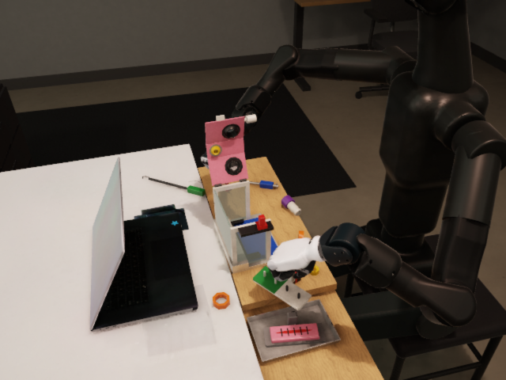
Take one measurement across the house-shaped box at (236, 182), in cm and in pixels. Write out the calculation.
Actual span ≈ 39.8 cm
Opposite edges: (226, 118), (251, 269)
Apparent span = √((251 - 226)² + (269 - 118)²) = 153 px
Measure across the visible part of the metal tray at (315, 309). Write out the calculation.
Actual span ≈ 18.9 cm
Opposite edges: (254, 340), (330, 319)
Apparent span = √((330 - 254)² + (340 - 319)²) = 79 px
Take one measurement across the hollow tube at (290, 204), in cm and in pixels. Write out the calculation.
Actual span ≈ 7.1 cm
Opposite edges: (283, 197), (300, 214)
Apparent span = √((300 - 283)² + (214 - 197)²) = 24 px
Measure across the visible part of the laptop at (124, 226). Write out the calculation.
Actual span ≈ 39.9 cm
Opposite edges: (113, 171), (144, 320)
Apparent span = √((144 - 113)² + (320 - 171)²) = 152 px
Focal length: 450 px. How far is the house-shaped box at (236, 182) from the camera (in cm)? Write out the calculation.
Depth = focal length × actual span / apparent span = 450 × 39.8 / 153 = 117.1 cm
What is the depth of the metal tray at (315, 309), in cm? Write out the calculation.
Depth = focal length × actual span / apparent span = 450 × 18.9 / 79 = 107.7 cm
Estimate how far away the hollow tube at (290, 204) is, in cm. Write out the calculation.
Depth = focal length × actual span / apparent span = 450 × 7.1 / 24 = 133.1 cm
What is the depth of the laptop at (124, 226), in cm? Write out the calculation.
Depth = focal length × actual span / apparent span = 450 × 39.9 / 152 = 118.1 cm
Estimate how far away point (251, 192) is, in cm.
146.7
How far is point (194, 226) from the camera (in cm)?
133.8
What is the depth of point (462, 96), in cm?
102.5
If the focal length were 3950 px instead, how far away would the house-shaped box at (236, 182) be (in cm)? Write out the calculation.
Depth = focal length × actual span / apparent span = 3950 × 39.8 / 153 = 1027.5 cm
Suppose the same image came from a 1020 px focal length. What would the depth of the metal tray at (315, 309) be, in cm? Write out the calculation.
Depth = focal length × actual span / apparent span = 1020 × 18.9 / 79 = 244.0 cm
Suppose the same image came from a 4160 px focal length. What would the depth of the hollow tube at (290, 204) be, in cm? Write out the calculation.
Depth = focal length × actual span / apparent span = 4160 × 7.1 / 24 = 1230.7 cm
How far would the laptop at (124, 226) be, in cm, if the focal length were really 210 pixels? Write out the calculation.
Depth = focal length × actual span / apparent span = 210 × 39.9 / 152 = 55.1 cm
